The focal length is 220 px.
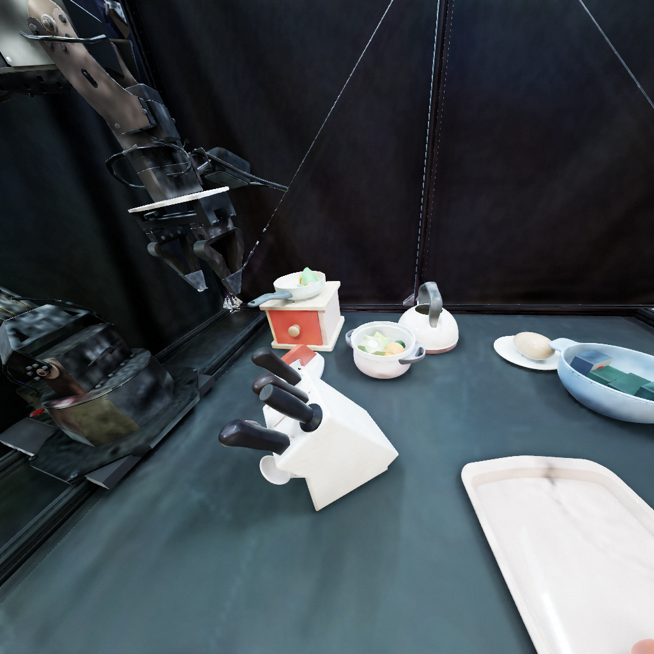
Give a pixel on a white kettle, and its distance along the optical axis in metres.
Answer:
(433, 319), 0.409 metres

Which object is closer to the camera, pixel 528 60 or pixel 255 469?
pixel 255 469

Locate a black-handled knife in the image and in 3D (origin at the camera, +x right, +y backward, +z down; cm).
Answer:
(269,357), at (-5.1, -19.6, 2.7)

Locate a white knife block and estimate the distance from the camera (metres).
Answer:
[325, 460], 0.200 metres

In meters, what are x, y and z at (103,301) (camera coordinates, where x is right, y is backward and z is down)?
(-0.454, -0.445, -0.051)

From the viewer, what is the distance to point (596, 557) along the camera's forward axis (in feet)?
0.600

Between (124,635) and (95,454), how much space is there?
0.648 ft

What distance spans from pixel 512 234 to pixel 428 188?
206 mm

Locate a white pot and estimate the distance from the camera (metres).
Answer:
(398, 364), 0.370 metres

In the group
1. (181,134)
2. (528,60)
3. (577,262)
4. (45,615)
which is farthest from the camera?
(181,134)

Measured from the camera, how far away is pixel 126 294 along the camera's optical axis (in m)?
0.475

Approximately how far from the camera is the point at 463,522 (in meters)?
0.213

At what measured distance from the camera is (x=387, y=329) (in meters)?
0.449

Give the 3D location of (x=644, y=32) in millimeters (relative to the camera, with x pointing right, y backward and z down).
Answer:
(449, -310, -417)

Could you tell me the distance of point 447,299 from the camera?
1.877 feet

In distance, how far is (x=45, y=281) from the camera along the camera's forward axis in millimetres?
387

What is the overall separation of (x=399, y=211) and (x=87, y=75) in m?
0.484

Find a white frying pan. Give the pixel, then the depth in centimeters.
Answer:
[288,281], 53.0 centimeters

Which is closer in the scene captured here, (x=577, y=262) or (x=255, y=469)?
(x=255, y=469)

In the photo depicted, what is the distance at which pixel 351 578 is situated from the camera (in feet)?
0.626

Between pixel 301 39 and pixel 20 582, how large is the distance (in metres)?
0.840

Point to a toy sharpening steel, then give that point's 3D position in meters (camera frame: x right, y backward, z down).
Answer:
(290, 405), at (-0.027, -0.161, 0.058)

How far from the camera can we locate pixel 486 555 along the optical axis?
19.3 cm
